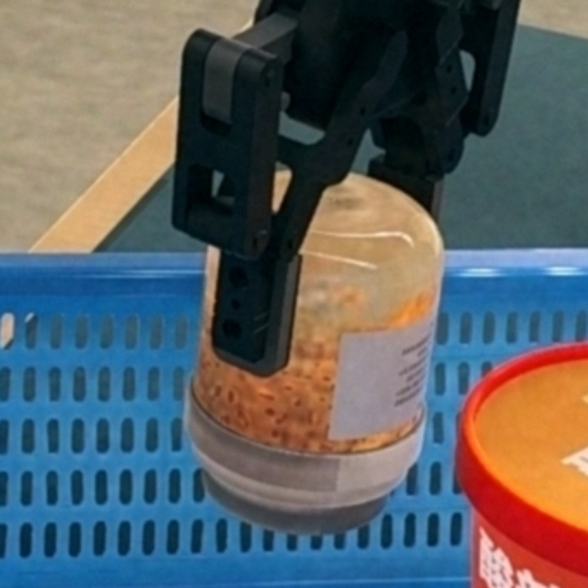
> Distance of the point at (81, 242) from camera < 60 cm?
nope
> I'd like the distance from the camera to the point at (565, 548). Measure in centimeters.
87.3 cm
> How far away does the point at (381, 4) sit from the point where this was shot? Measure in centimeters.
88.4 cm
> Can you tell how far the point at (304, 131) is from the camera? Measure in centimeters.
136.9 cm
> Please report the distance between the lens and the point at (463, 279). Measure in centimeters.
103.1 cm
> If I'm looking through this camera, how far away is the point at (460, 568)? Measure in centimeters.
105.7 cm
